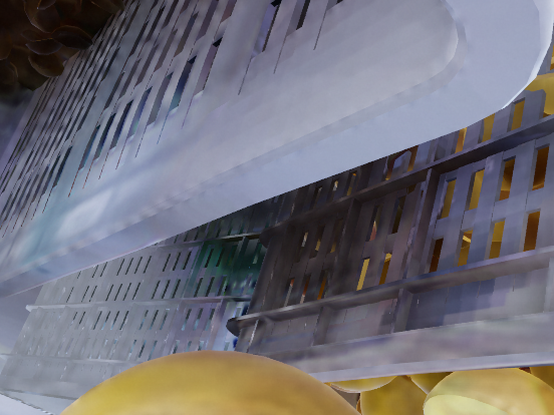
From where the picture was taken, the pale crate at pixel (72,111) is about 407 mm away.
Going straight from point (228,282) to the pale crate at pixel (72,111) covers 280 mm.
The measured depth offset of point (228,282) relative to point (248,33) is 409 mm.
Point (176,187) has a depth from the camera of 214 mm.
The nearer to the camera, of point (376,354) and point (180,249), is point (376,354).
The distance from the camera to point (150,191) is 231 mm.
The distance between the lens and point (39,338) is 819 mm.
